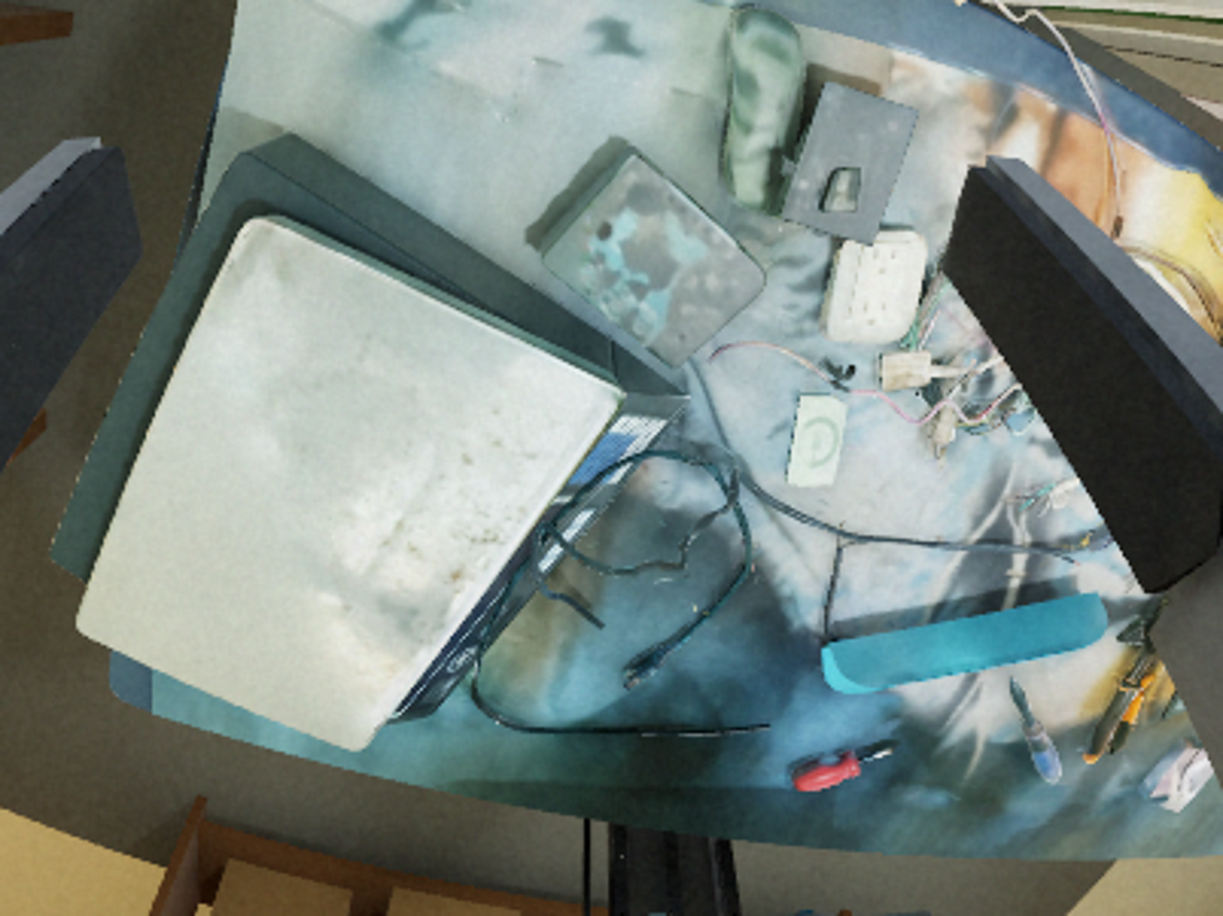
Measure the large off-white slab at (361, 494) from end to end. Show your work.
Actual span ≈ 27.5 cm
Opposite edges: (134, 348), (504, 586)
Span in pixels = sqrt((504 - 134)^2 + (586 - 348)^2) = 440 px
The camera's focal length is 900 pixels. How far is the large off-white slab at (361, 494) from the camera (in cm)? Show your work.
Distance = focal length * actual span / span in pixels = 900 * 27.5 / 440 = 56.2 cm
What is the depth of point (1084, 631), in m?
0.593
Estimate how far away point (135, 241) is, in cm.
8.2
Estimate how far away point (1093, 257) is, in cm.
6.4
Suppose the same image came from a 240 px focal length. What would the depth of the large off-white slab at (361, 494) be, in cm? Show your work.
Distance = focal length * actual span / span in pixels = 240 * 27.5 / 440 = 15.0 cm
